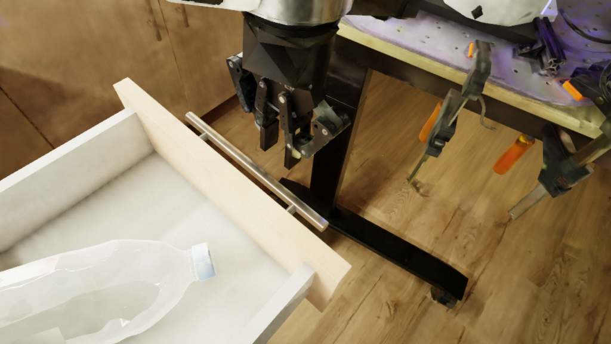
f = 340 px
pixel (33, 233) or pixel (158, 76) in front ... pixel (33, 233)
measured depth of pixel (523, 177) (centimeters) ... 134.4
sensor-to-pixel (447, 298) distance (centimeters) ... 101.3
